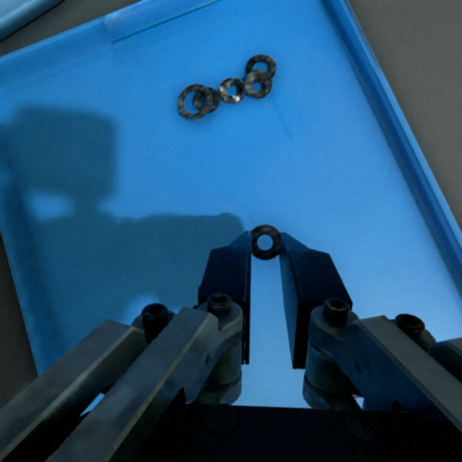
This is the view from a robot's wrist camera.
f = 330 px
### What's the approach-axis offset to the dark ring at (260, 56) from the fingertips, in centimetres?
About 7.2cm along the axis.

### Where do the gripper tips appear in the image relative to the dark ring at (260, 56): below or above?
In the image, the gripper tips are below the dark ring at (260, 56).

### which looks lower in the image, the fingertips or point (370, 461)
In the image, point (370, 461) appears lower than the fingertips.

